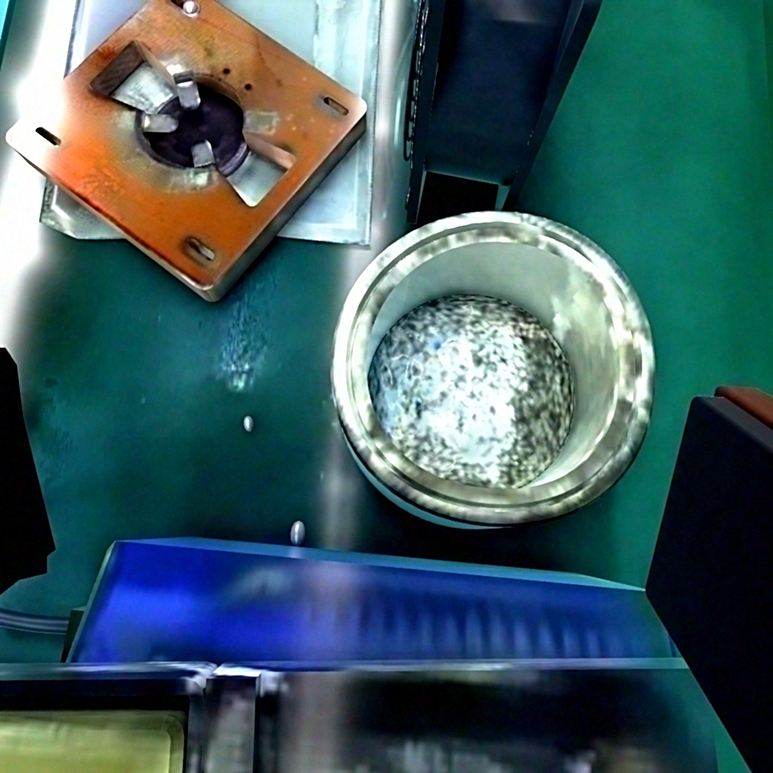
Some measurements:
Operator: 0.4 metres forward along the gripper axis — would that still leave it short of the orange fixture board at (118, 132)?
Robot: No
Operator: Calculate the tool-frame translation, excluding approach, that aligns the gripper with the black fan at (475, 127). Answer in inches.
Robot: The alignment correction needed for the black fan at (475, 127) in the gripper's own frame is 1.2 inches right and 1.8 inches up.
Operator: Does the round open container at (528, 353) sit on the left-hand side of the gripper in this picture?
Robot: No
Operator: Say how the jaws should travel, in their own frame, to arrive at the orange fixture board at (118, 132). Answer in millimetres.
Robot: In the end effector's own frame, reaching the orange fixture board at (118, 132) takes a move of 106 millimetres left, 47 millimetres up and 203 millimetres forward.
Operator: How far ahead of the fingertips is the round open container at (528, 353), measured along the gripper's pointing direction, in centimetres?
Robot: Along the tool axis, the round open container at (528, 353) sits beyond the tool tip by 16.6 centimetres.
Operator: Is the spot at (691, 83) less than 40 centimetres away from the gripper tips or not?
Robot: Yes
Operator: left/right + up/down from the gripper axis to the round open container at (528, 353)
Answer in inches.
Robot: In gripper coordinates, pointing the fingers straight at the round open container at (528, 353) calls for a shift of 2.2 inches right and 1.3 inches down.
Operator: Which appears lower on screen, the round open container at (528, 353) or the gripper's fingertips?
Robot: In the frame, the gripper's fingertips appear lower than the round open container at (528, 353).
